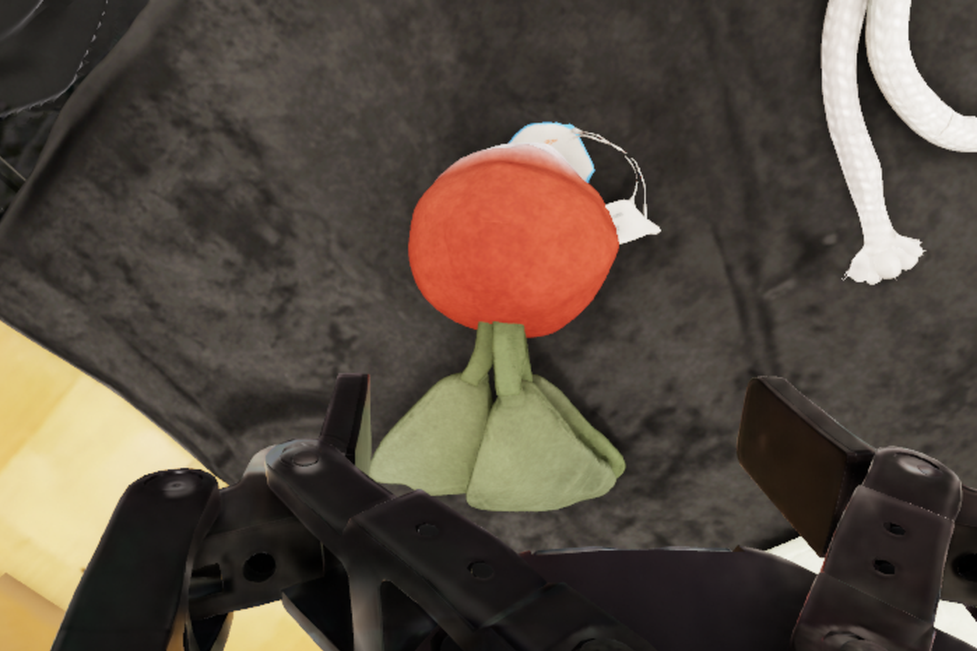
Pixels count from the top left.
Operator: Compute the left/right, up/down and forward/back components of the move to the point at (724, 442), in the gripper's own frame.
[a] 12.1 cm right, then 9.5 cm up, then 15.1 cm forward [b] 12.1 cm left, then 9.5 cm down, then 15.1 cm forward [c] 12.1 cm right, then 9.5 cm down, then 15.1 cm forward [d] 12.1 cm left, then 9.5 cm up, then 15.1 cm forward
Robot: c
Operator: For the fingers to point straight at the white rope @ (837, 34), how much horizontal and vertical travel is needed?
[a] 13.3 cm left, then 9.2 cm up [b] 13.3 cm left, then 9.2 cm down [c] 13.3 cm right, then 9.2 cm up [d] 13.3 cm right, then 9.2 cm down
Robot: c
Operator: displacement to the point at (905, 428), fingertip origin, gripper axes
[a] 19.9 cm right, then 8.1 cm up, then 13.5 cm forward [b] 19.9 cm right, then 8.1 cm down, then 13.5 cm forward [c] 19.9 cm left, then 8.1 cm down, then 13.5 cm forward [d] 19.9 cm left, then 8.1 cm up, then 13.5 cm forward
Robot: b
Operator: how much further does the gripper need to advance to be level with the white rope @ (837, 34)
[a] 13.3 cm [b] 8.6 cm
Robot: a
